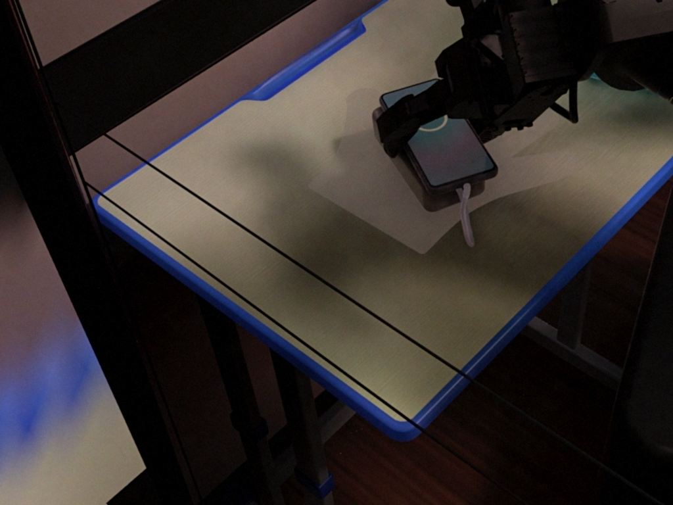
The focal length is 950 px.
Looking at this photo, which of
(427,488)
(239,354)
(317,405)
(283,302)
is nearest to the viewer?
(283,302)

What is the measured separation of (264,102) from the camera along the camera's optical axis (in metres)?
1.13

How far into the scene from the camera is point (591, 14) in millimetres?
691

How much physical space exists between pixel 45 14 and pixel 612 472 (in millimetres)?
651

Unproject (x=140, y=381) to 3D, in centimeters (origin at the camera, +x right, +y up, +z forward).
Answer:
(-26.8, -17.6, 130.2)

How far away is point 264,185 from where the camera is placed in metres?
1.03

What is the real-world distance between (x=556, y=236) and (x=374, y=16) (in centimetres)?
44.5

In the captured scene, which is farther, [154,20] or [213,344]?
[213,344]

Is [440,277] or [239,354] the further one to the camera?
[239,354]

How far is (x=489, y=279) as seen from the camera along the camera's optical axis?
915mm

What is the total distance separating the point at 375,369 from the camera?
2.808ft

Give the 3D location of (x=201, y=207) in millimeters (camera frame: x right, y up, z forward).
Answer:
(-145, 48, 1020)

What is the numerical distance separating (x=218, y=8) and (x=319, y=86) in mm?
160

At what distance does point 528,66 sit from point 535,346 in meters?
1.07

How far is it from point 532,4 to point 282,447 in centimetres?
106.9

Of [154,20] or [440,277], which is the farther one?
[154,20]

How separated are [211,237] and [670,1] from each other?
507mm

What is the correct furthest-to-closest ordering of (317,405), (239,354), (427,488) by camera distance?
(317,405) → (427,488) → (239,354)

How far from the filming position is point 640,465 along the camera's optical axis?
125.4 centimetres

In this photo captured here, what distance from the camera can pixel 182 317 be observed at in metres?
1.29

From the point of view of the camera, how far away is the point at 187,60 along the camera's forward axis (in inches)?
41.67

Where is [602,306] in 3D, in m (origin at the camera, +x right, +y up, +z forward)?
(0.499, -0.102, 1.779)

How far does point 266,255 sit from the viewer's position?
96.4cm
